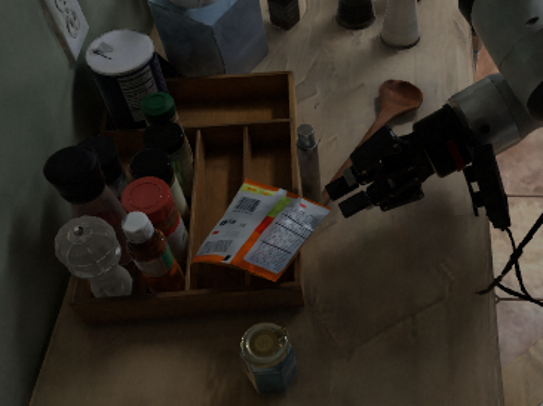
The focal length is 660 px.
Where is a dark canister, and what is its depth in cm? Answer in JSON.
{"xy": [120, 54], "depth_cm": 83.9}
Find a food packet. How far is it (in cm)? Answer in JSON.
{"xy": [264, 214], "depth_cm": 79.3}
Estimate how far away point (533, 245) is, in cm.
194.1
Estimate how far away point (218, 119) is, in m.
0.966
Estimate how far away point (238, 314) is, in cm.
79.9
